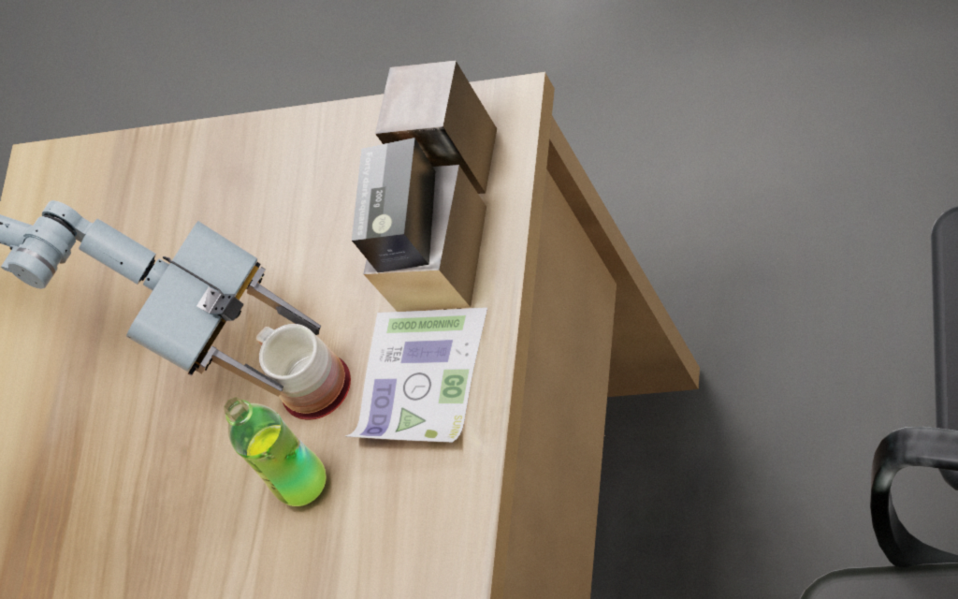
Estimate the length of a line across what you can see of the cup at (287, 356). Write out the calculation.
Actual span ≈ 11.8 cm
Endpoints: (261, 330), (332, 401)
Span in the image = √((332 - 261)² + (401 - 330)²) = 100 px
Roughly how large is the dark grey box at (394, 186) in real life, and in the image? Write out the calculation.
Actual span ≈ 15.1 cm
Endpoints: (389, 271), (398, 141)
Span in the image = √((398 - 389)² + (271 - 141)²) = 130 px
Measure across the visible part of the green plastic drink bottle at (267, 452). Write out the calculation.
Actual span ≈ 6.1 cm
Endpoints: (251, 467), (291, 431)
Span in the image = √((291 - 251)² + (467 - 431)²) = 54 px
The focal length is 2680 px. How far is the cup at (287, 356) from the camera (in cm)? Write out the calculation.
Distance = focal length · actual span / span in the image = 2680 · 11.8 / 100 = 316.2 cm
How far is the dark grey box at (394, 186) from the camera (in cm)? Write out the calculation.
Distance = focal length · actual span / span in the image = 2680 · 15.1 / 130 = 311.3 cm
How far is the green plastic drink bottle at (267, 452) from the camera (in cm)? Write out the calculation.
Distance = focal length · actual span / span in the image = 2680 · 6.1 / 54 = 302.7 cm
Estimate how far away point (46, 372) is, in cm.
333.5
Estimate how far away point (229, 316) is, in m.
3.060
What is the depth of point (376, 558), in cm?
302.6
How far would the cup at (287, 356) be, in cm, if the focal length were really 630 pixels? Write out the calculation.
Distance = focal length · actual span / span in the image = 630 · 11.8 / 100 = 74.3 cm
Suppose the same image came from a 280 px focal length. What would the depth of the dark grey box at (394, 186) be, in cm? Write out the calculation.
Distance = focal length · actual span / span in the image = 280 · 15.1 / 130 = 32.5 cm
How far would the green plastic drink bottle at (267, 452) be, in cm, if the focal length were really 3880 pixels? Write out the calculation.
Distance = focal length · actual span / span in the image = 3880 · 6.1 / 54 = 438.3 cm
